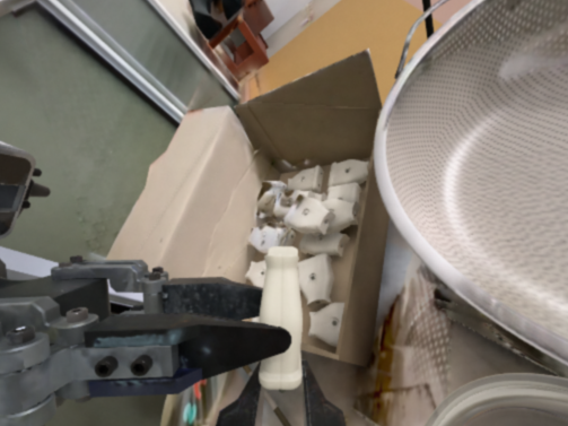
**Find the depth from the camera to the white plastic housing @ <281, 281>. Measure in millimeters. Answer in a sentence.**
Relative to the camera, the white plastic housing @ <281, 281> sits at a depth of 89 mm.

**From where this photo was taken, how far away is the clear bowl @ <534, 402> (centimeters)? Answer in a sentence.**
The range from the camera to the clear bowl @ <534, 402> is 11.7 cm.

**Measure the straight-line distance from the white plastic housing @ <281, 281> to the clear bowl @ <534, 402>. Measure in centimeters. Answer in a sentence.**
The estimated distance from the clear bowl @ <534, 402> to the white plastic housing @ <281, 281> is 14.6 cm.

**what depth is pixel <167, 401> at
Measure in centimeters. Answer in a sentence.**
Seen from the camera, pixel <167, 401> lies at a depth of 28.0 cm.

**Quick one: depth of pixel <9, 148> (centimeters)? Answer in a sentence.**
Pixel <9, 148> appears at a camera distance of 10.9 cm.

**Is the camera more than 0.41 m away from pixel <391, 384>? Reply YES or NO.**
NO

